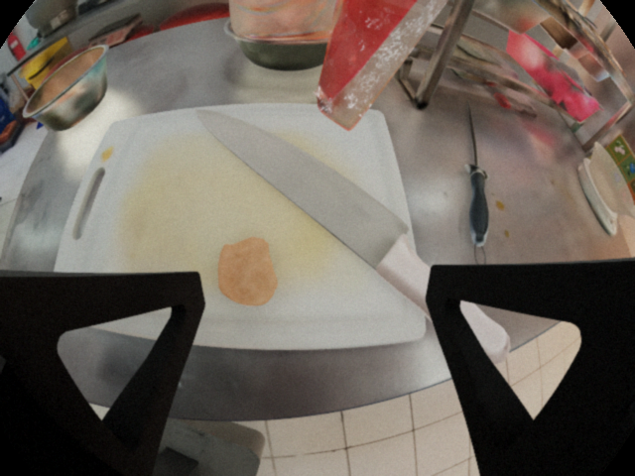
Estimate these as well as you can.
**What's the distance from the claw tips to the flat tan chicken at x=250, y=270?
(a) 9.4 centimeters
(b) 18.1 centimeters**
(a) 9.4 centimeters

**Am I supposed to move up or down in my camera frame to point at the metal rack at x=459, y=12?
(a) down
(b) up**
(b) up

**does the gripper need to shift right to line up with the white handled kitchen knife at x=398, y=267
(a) No
(b) Yes**
(b) Yes

**Is the gripper currently to the right of the knife sharpening steel at x=481, y=217, so that it must move left?
(a) Yes
(b) No**
(b) No

**Sideways and up-down adjustment to point the claw at the steel bowl at x=74, y=88?
(a) left by 32.8 centimeters; up by 18.3 centimeters
(b) right by 32.8 centimeters; down by 18.3 centimeters
(c) left by 32.8 centimeters; down by 18.3 centimeters
(d) right by 32.8 centimeters; up by 18.3 centimeters**
(a) left by 32.8 centimeters; up by 18.3 centimeters

**Which is more near to the fingers, the surface at x=74, y=217 or the surface at x=217, y=175?
(a) the surface at x=217, y=175
(b) the surface at x=74, y=217**
(a) the surface at x=217, y=175

